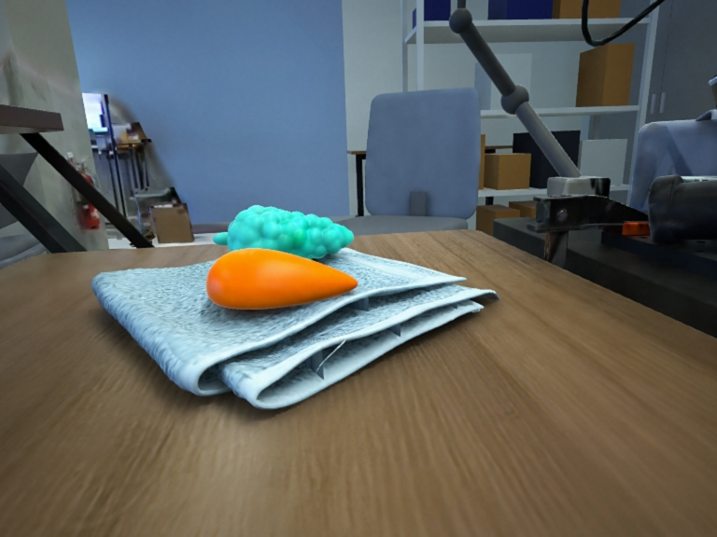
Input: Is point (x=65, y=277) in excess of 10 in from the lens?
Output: yes
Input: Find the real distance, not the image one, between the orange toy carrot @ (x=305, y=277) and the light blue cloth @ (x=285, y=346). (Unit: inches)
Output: 1.4
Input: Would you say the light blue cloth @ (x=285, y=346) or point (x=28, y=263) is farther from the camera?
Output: point (x=28, y=263)
